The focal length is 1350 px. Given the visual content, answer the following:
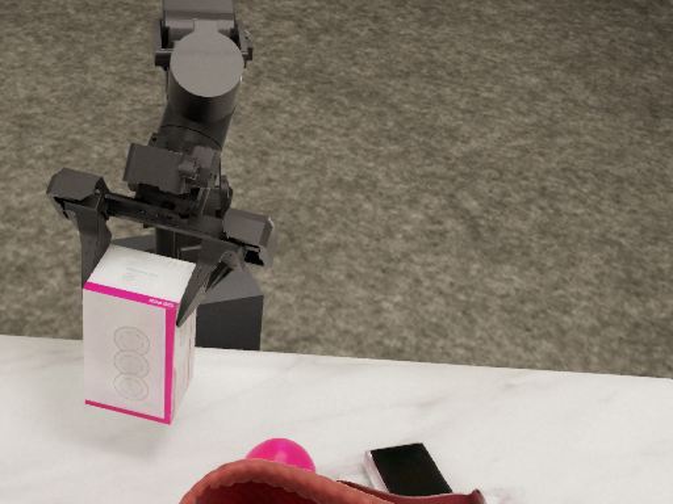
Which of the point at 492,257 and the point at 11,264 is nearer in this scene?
the point at 11,264

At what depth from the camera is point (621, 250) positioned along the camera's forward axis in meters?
2.918

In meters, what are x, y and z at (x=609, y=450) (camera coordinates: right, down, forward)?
(0.252, 0.184, 1.249)

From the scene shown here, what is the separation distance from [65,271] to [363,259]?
60.7cm

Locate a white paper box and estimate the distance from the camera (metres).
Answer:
(154, 382), 1.113 metres

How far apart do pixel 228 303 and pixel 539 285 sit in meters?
1.473

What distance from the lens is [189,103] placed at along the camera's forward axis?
3.460ft

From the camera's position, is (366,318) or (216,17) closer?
(216,17)

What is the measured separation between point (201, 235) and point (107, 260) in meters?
0.080

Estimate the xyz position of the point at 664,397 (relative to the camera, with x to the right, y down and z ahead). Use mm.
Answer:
(322, 143, 1324)

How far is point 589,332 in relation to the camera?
8.692 feet

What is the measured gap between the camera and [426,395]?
1292mm

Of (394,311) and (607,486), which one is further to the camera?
(394,311)

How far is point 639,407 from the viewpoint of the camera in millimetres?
1307

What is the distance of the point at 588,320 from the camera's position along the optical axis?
2683 mm

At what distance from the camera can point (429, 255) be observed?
2.830 m

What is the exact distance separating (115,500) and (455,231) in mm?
1855

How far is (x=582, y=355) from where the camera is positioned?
258.5cm
